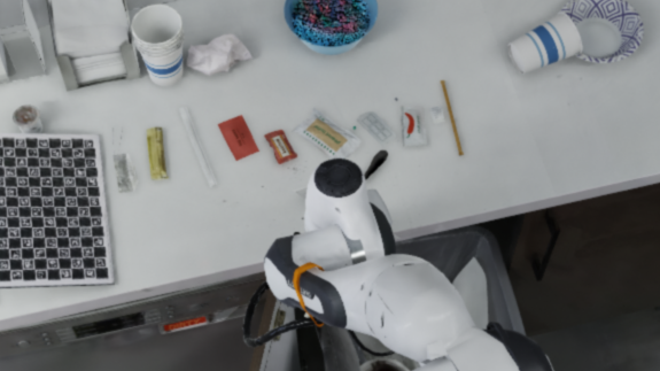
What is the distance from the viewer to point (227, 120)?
2.141 metres

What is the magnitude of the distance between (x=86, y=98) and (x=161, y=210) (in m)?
0.282

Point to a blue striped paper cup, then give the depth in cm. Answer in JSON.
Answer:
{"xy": [525, 55], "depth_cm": 213.2}

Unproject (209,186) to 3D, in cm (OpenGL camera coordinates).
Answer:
(-21.4, -0.2, -207.3)

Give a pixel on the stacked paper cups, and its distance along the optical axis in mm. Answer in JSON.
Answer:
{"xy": [156, 28], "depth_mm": 2122}

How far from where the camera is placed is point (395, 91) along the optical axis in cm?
216.9

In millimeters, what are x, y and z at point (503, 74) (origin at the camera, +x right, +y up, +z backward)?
(325, 208, -2186)

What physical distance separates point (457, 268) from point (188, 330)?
621mm

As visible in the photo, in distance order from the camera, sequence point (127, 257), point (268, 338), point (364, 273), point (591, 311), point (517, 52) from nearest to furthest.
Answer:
point (364, 273) < point (268, 338) < point (127, 257) < point (517, 52) < point (591, 311)

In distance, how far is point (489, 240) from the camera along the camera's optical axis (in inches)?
93.13

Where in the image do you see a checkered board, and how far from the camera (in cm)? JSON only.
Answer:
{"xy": [55, 191], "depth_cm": 203.2}

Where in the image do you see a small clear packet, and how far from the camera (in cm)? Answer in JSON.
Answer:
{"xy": [121, 160], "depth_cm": 209.7}

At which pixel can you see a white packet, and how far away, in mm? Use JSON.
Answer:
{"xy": [410, 137], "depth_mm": 2113}

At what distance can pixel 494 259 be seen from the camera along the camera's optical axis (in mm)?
2346

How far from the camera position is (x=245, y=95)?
216.6 centimetres

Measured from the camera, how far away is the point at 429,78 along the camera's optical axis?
2.182m

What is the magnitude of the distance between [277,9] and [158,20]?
262 mm

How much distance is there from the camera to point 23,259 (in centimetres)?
194.8

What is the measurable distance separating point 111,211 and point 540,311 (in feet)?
3.434

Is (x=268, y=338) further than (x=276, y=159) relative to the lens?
No

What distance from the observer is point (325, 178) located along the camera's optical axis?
1618mm

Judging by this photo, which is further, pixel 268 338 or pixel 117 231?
pixel 117 231
